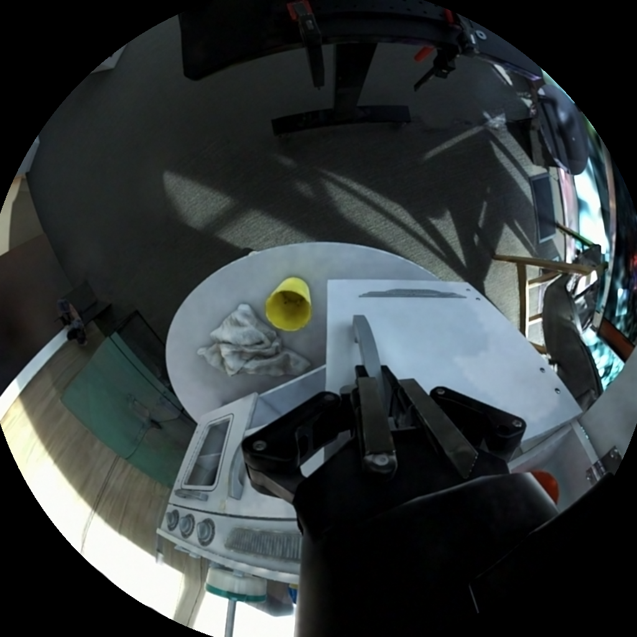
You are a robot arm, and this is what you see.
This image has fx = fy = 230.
Query: Farther one, the white cloth at (264, 350) or point (359, 372)? Reply in plain English.
Result: The white cloth at (264, 350) is farther.
Query: Is point (283, 305) nearer to the camera than point (453, 403), or the other way round? Reply in plain English.
Result: Point (453, 403) is nearer the lens.
Query: Find the depth of point (371, 116). Reply in plain English.
Result: About 69.4 cm from the camera.
Query: Point (213, 541) nearer to the lens than point (231, 564)? Answer yes or no.
Result: No.
Query: Compute the depth of point (272, 489) in camera coordinates. Reply in plain English.
Result: The camera is 7.0 cm from point (272, 489).
